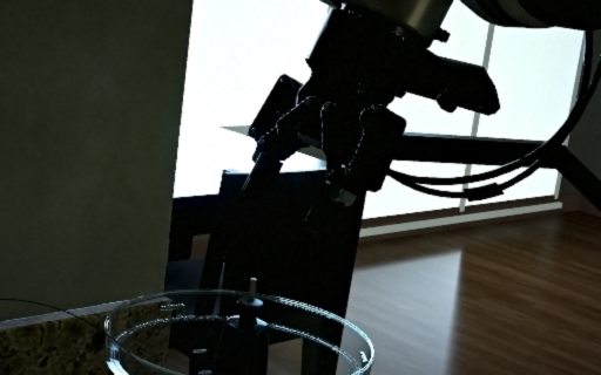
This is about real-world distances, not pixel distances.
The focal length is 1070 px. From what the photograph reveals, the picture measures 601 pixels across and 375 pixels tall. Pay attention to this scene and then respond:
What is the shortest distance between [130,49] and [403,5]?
26.2 centimetres

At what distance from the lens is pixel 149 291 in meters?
1.006

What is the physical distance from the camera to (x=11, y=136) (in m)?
0.862

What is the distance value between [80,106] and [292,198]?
60.51 inches

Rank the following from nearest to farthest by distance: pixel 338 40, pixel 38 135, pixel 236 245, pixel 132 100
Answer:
pixel 338 40
pixel 38 135
pixel 132 100
pixel 236 245

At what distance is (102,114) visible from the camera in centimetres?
92.0

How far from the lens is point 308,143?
2.742 feet

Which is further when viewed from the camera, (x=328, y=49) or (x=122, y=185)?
(x=122, y=185)

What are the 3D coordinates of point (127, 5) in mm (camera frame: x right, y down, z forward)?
(-148, -156, 910)

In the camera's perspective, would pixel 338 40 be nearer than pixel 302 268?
Yes

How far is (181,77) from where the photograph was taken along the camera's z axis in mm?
970

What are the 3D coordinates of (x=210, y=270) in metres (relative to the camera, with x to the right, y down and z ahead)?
(-0.201, 0.186, 2.392)

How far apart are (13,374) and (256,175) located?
0.269 m

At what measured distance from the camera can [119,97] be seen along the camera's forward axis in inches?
36.51

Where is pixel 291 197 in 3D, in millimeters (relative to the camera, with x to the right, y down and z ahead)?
(-20, 23, 2423)

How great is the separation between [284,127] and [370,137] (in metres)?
0.099

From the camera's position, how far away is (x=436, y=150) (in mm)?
1242

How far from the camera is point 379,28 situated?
2.601ft

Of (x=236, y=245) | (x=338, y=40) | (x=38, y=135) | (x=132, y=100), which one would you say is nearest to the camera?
(x=338, y=40)

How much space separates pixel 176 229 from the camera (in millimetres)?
2476

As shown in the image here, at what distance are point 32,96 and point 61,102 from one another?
28mm

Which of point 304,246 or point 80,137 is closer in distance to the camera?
point 80,137

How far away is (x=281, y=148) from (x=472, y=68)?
166 mm
